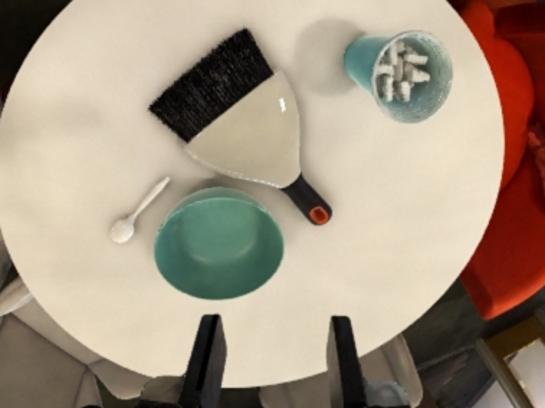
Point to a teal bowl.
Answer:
[204, 249]

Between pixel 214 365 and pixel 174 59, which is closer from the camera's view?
pixel 214 365

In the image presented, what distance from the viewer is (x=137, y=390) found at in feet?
3.098

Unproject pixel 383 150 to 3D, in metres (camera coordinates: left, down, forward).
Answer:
(-0.160, -0.079, 0.457)

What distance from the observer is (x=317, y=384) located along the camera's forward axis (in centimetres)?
108.0

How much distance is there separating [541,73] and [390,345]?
1011 millimetres

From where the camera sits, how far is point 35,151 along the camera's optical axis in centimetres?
35.9

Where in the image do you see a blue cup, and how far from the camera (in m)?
(430, 92), 0.316 m

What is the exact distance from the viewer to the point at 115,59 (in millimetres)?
328

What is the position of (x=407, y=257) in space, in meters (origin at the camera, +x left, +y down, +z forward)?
(-0.259, 0.103, 0.592)

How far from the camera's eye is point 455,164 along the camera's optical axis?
1.624ft

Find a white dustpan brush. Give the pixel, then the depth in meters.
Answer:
[256, 119], 0.368 meters

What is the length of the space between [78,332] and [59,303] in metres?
0.086

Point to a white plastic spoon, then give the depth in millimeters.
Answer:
(125, 232), 431 millimeters

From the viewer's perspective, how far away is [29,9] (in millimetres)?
772

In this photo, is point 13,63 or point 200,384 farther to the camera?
point 13,63

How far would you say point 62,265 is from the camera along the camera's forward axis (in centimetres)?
45.8

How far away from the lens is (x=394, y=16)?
13.96 inches

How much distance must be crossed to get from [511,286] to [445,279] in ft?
1.268

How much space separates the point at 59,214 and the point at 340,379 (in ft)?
1.538

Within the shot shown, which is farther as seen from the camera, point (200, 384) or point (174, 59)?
point (174, 59)
